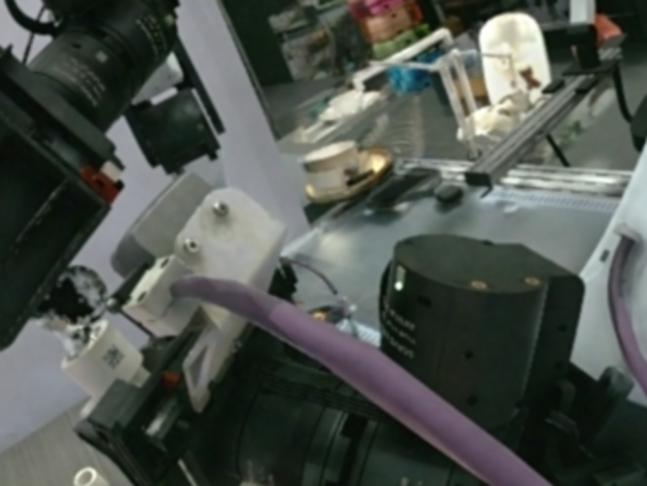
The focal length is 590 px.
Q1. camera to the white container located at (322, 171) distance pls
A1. About 120.9 cm.

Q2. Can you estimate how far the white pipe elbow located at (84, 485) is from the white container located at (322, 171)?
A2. About 77.0 cm.

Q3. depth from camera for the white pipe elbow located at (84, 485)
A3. Close to 67.5 cm.

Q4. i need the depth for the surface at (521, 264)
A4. Around 20.0 cm.

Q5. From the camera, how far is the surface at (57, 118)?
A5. Roughly 23.8 cm from the viewpoint.

